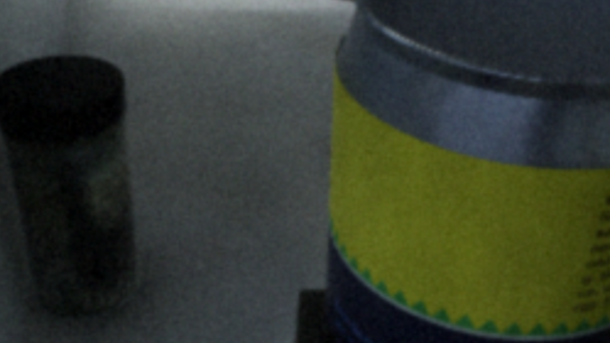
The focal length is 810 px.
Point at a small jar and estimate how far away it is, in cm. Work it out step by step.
Location: (64, 187)
Endpoints: (53, 56), (86, 318)
Size in the image = √((86 − 53)² + (318 − 56)²) = 264 px
Real size ≈ 9.8 cm
Depth = focal length × real size / size in the image = 810 × 9.8 / 264 = 30.1 cm
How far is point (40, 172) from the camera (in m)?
0.274
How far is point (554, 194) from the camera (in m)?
0.102
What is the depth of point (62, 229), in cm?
28.7
